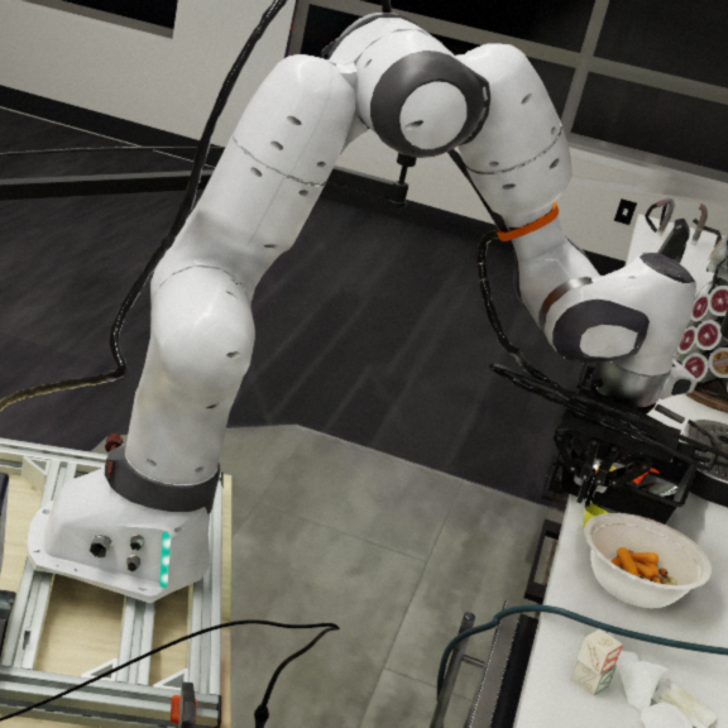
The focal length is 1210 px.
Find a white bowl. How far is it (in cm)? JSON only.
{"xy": [611, 537], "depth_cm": 154.1}
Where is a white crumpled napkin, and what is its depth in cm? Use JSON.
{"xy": [633, 678], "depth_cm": 130.9}
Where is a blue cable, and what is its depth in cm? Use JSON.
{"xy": [676, 643], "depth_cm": 136.4}
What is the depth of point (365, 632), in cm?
271.4
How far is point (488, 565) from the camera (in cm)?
304.0
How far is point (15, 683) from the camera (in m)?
1.27
